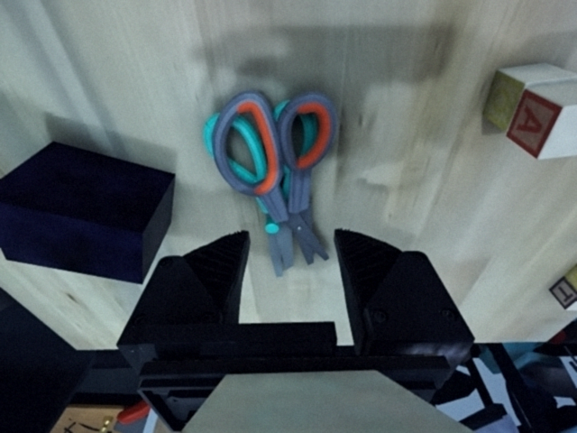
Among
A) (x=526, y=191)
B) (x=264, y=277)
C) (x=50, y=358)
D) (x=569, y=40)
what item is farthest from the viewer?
(x=50, y=358)

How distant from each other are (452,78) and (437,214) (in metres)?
0.125

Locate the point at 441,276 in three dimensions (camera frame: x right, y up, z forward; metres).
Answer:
(0.182, -0.071, 0.333)

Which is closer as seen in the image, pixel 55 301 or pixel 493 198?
pixel 493 198

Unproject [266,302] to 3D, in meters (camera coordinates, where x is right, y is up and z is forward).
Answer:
(-0.029, -0.114, 0.369)

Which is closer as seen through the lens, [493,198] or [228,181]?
[228,181]

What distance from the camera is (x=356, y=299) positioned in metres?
0.135

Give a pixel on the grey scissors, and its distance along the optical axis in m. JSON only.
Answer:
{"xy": [275, 200], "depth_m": 0.233}

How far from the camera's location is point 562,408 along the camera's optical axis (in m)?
1.039

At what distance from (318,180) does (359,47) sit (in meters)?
0.102

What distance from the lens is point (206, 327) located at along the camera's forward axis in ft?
0.340

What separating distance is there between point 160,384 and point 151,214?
134mm

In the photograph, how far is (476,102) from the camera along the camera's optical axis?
199 millimetres

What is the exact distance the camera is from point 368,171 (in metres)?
0.237

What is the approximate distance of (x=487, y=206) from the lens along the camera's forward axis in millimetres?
262

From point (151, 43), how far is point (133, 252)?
136 mm

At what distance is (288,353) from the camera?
95mm

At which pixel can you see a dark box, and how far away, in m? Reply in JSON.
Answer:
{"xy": [113, 195], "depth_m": 0.199}

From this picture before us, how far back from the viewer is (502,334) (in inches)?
16.85
